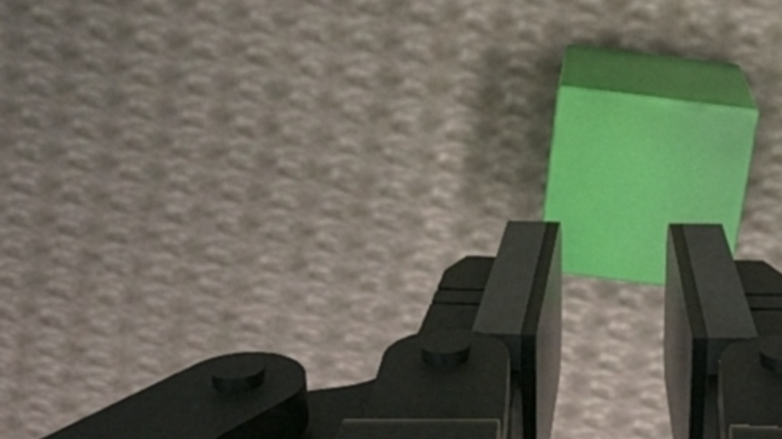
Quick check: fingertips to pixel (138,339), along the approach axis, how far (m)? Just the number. 0.106
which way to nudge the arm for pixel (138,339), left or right left
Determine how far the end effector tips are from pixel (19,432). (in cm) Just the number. 19.3
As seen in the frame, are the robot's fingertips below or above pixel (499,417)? above
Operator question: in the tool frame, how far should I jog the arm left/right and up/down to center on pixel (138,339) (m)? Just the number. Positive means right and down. [-0.107, 0.056]
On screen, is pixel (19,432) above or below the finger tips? below
